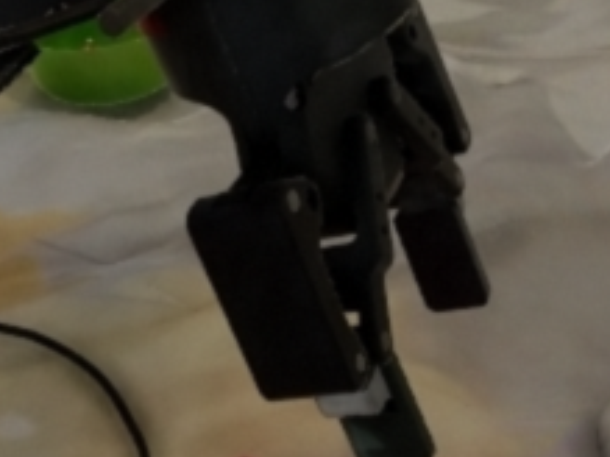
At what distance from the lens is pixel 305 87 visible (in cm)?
32.7

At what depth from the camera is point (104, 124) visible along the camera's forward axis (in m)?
0.681

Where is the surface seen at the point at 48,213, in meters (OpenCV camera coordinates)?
(-0.133, -0.008, 0.628)

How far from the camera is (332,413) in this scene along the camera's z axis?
0.342 m

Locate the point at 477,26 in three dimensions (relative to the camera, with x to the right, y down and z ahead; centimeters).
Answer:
(10.4, -12.4, 77.2)

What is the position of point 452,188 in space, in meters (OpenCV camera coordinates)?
(0.046, -0.013, 0.406)

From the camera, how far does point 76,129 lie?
2.217 ft

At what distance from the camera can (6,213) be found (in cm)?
63.4

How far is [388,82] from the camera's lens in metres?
0.361

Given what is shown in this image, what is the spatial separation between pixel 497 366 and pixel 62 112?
0.980 feet

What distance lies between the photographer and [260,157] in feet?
1.072

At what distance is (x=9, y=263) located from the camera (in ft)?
1.944

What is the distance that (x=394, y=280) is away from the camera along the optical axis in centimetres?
57.6
